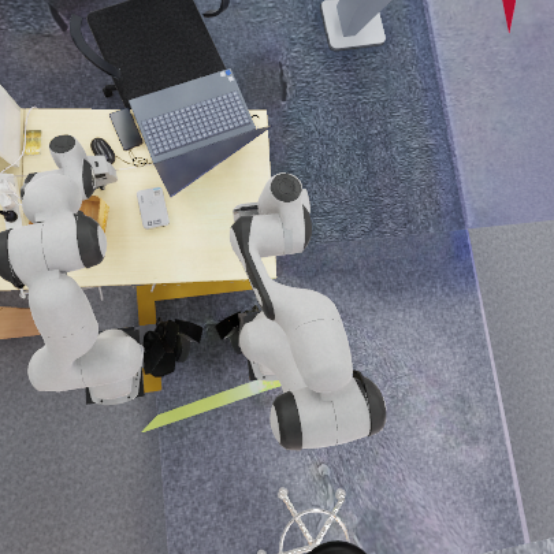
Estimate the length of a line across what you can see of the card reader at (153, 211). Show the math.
Real size ~ 13.6 cm
Endpoints: (149, 188), (157, 228)
Size in pixels = sqrt((157 - 149)**2 + (228 - 188)**2) = 41 px
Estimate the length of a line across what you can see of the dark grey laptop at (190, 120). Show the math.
Real size ~ 39.2 cm
Endpoints: (147, 150), (238, 87)
Size in pixels = sqrt((238 - 147)**2 + (150 - 87)**2) = 111 px
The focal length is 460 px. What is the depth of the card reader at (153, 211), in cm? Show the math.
Distance from the camera = focal length * real size / size in pixels = 460 * 13.6 / 41 = 152.6 cm
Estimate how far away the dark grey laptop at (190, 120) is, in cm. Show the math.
Distance from the camera = focal length * real size / size in pixels = 460 * 39.2 / 111 = 162.5 cm
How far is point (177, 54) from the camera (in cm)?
194.8
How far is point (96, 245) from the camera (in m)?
0.926
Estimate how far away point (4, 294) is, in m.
2.125
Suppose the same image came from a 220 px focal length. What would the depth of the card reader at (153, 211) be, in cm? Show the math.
Distance from the camera = focal length * real size / size in pixels = 220 * 13.6 / 41 = 73.0 cm
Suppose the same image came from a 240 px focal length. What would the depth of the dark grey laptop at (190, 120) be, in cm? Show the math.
Distance from the camera = focal length * real size / size in pixels = 240 * 39.2 / 111 = 84.8 cm
